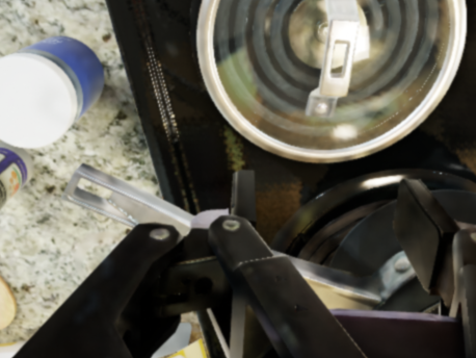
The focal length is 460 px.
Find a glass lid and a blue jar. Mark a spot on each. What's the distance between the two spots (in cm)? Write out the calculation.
Glass lid: at (300, 9), depth ≈ 29.0 cm
Blue jar: at (77, 59), depth ≈ 34.3 cm
Offset across the image ≈ 16.2 cm
Depth offset = 34.3 - 29.0 = 5.3 cm
Straight-line distance = √(offset across the image² + depth offset²) = √(16.2² + 5.3²) = 17.0 cm
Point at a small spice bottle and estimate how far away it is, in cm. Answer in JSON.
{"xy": [8, 161], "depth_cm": 38.2}
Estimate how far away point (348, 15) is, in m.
0.266
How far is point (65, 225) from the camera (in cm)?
43.6
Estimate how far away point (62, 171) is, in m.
0.417
